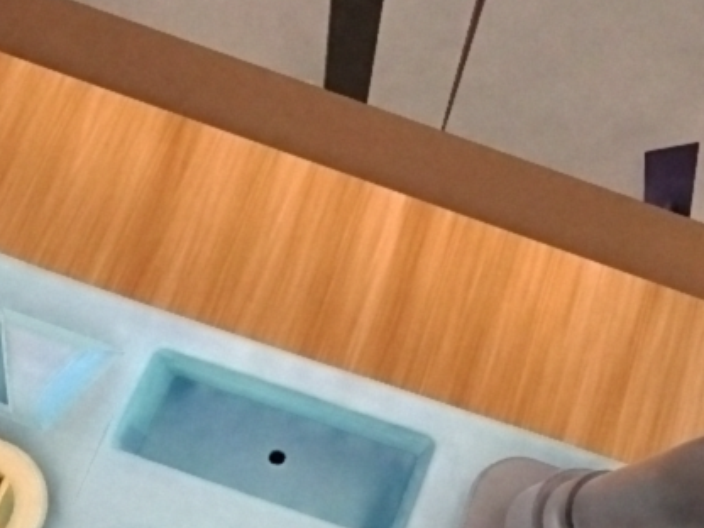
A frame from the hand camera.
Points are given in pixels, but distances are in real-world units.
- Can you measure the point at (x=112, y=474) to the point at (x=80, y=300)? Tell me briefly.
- Just about 2.2 inches.
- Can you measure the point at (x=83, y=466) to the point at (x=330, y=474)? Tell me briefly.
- Just about 3.3 inches.
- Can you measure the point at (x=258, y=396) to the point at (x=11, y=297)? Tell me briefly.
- Just about 3.4 inches.
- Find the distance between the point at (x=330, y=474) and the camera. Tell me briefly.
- Its depth is about 13.1 inches.
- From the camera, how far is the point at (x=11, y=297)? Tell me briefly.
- Its depth is about 12.2 inches.
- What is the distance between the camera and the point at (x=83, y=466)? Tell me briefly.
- Maybe 11.6 inches.
